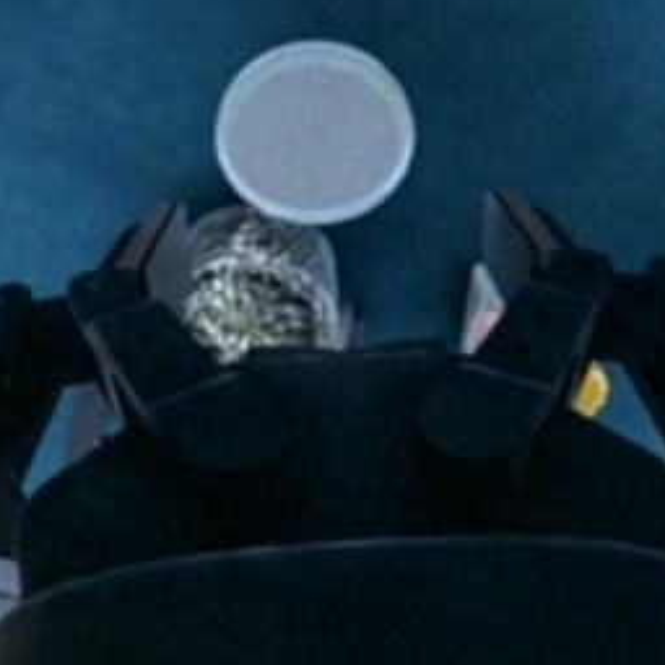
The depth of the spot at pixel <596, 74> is 6.6 inches.
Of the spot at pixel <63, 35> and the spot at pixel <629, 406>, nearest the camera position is the spot at pixel <63, 35>.
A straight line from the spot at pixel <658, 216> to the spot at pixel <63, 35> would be 8.9 inches long.
